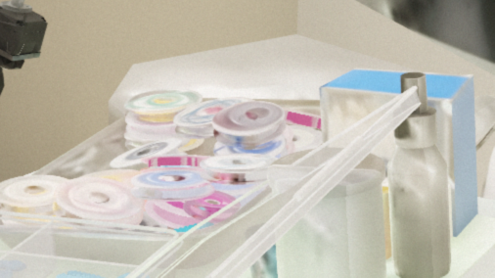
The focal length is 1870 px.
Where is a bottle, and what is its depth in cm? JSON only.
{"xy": [430, 235], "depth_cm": 111.5}
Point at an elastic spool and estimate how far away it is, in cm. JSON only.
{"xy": [218, 171], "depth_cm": 121.2}
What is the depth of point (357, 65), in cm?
211.1
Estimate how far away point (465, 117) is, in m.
1.19
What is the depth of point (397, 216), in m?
1.12
